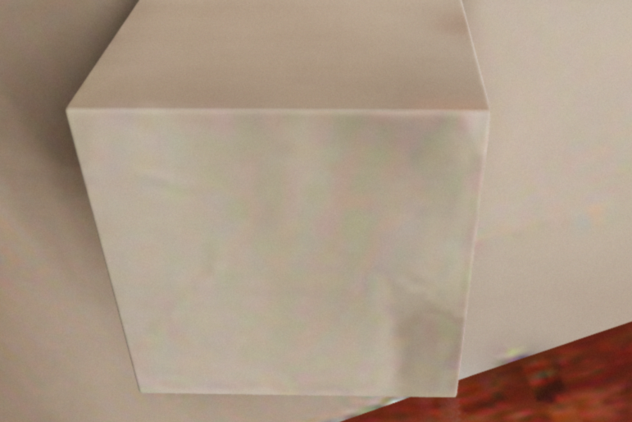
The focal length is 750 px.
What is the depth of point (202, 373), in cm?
13.6
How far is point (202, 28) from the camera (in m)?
0.126
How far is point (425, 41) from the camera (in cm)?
12.1
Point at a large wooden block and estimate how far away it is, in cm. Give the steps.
Location: (264, 234)
Edges: (88, 198), (481, 198)
Span in pixels = 481 - 88 = 393 px
True span: about 5.9 cm
Depth = focal length * true span / span in pixels = 750 * 5.9 / 393 = 11.3 cm
